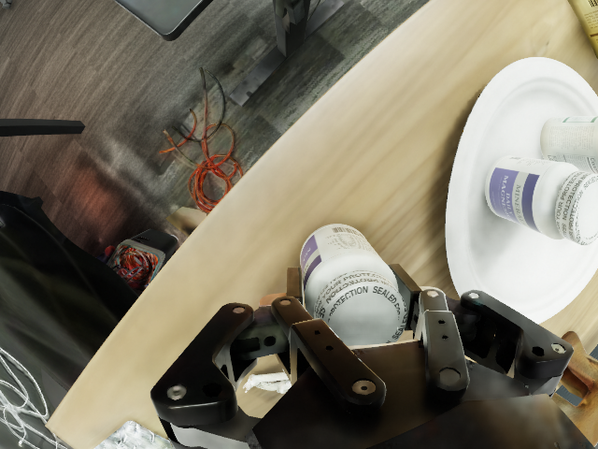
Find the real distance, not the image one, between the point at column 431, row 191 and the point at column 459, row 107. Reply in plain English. Somewhere around 62 millimetres.
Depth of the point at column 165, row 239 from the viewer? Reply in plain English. It's 1194 millimetres away.
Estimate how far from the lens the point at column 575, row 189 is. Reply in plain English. I'd estimate 112 millimetres.
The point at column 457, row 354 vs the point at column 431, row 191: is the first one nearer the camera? Yes.
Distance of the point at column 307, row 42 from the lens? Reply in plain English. Close to 1098 millimetres.
